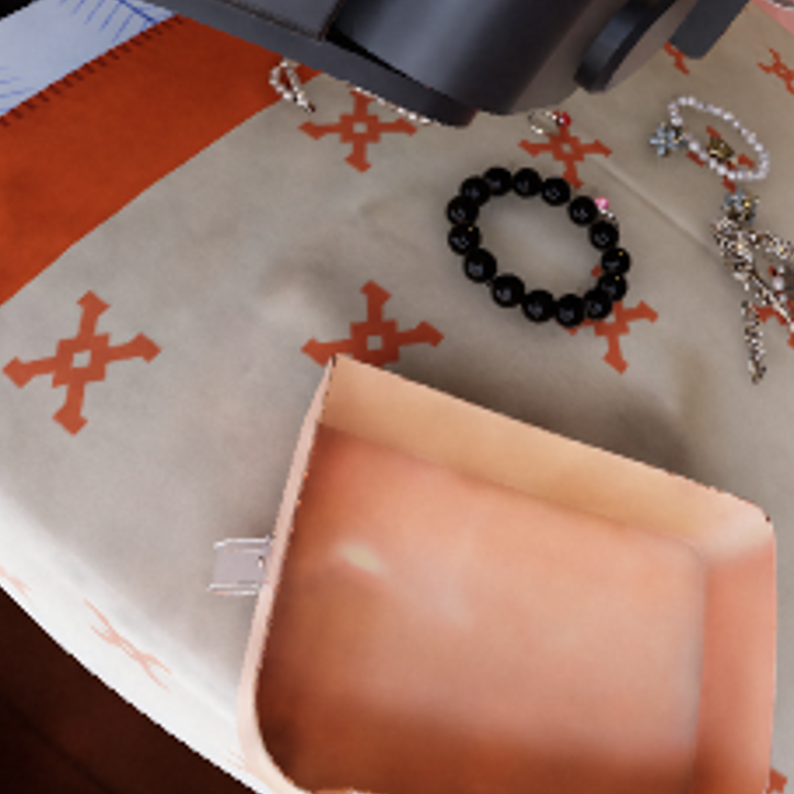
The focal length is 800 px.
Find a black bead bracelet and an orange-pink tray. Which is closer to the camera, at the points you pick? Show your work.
Black bead bracelet: pixel (603, 239), depth ~ 37.6 cm
Orange-pink tray: pixel (550, 582), depth ~ 30.3 cm
Compare the depths: 30.3 < 37.6
Closer to the camera: orange-pink tray
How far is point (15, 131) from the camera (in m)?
0.29
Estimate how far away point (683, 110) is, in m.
0.48
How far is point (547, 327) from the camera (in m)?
0.36
